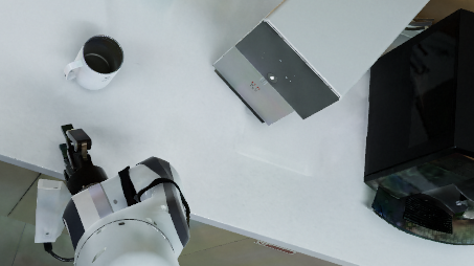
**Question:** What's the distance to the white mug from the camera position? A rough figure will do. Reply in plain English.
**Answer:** Looking through the camera, the white mug is about 1.3m away.

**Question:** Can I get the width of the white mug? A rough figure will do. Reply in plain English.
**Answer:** The real width of the white mug is roughly 0.1m.

